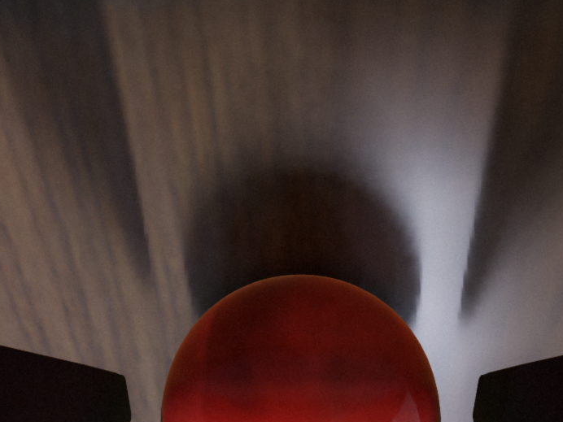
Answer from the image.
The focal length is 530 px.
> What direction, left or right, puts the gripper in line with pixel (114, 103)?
Looks like left.
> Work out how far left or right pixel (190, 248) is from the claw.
Should be 0.027 metres to the left.
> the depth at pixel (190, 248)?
Its depth is about 0.129 metres.
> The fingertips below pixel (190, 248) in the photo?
Yes.
